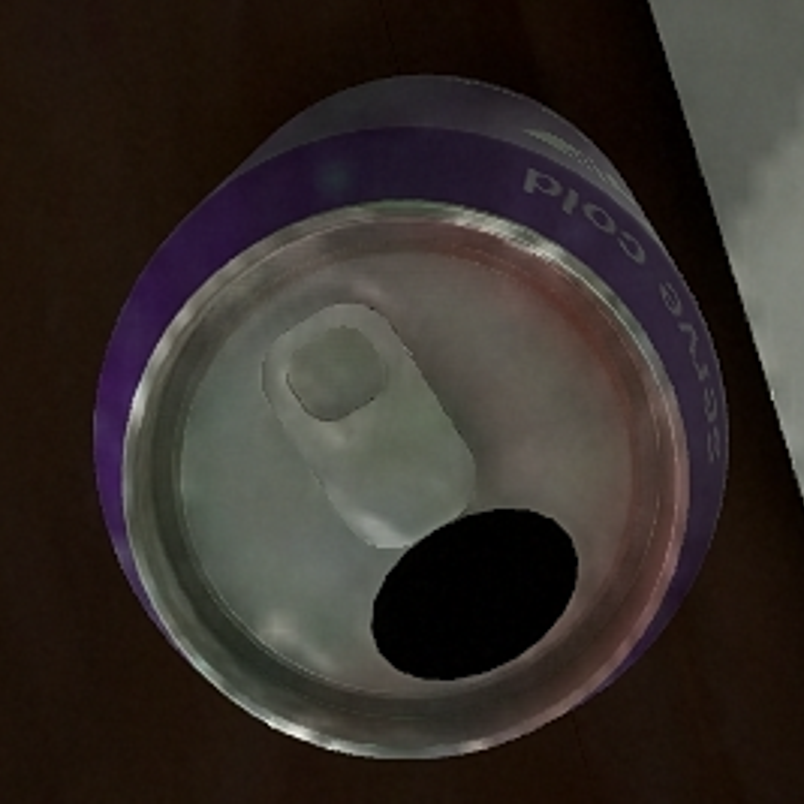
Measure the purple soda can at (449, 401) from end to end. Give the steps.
Real size ≈ 6.3 cm
Endpoints: (184, 655), (644, 215)
Size in pixels = √((644 - 184)² + (655 - 215)²) = 637 px
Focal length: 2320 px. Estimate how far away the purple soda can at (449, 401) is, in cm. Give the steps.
Depth = focal length × real size / size in pixels = 2320 × 6.3 / 637 = 22.9 cm
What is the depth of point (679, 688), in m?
0.351
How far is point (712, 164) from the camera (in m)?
0.334
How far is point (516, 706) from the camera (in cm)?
22.8
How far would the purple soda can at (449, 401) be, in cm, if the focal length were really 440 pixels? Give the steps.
Depth = focal length × real size / size in pixels = 440 × 6.3 / 637 = 4.4 cm
